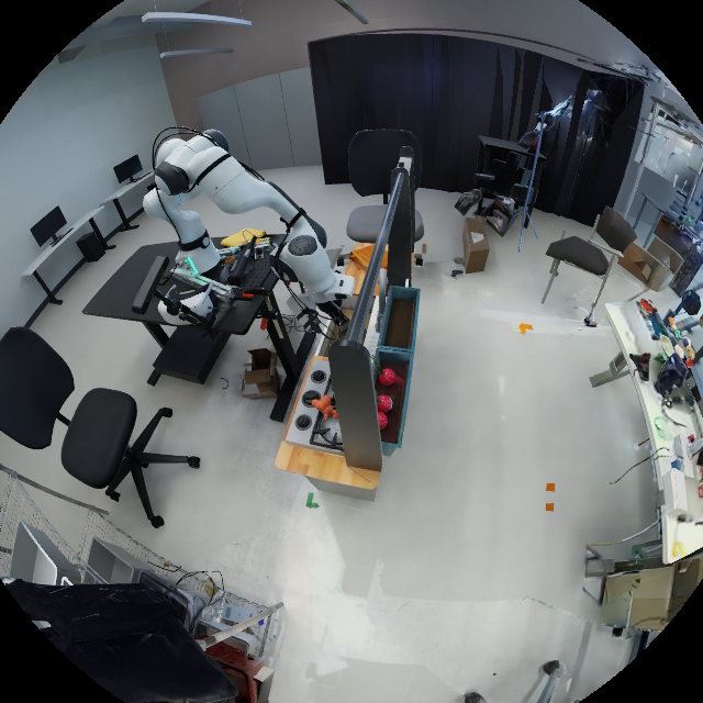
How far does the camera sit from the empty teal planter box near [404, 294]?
914 millimetres
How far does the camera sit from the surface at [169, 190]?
530 millimetres
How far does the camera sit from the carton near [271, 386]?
1491 millimetres
